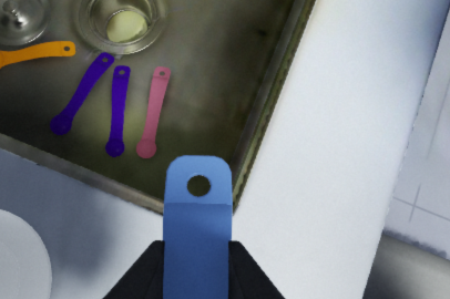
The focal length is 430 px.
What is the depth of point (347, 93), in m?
0.26
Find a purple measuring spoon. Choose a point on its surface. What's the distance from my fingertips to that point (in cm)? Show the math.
Where the fingertips would meet: at (196, 259), depth ≈ 11.2 cm
Purple measuring spoon: at (61, 123), depth ≈ 46.1 cm
Forward = object depth − fingertip depth = 46.1 − 11.2 = 34.9 cm
Right of the fingertips ≈ -15.7 cm
Down from the fingertips ≈ -4.5 cm
Distance = √(forward² + right² + down²) = √(34.9² + (-15.7)² + (-4.5)²) = 38.5 cm
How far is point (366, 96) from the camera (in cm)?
26.0
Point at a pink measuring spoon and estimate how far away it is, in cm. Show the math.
Position in the image: (147, 137)
Edges: (144, 158), (161, 66)
Apparent size = √((161 − 144)² + (158 − 66)²) = 94 px
True size ≈ 10.7 cm
Distance from the camera = focal length × true size ÷ apparent size = 430 × 10.7 ÷ 94 = 48.9 cm
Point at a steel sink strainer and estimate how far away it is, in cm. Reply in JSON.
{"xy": [10, 23], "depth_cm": 48.5}
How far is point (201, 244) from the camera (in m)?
0.11
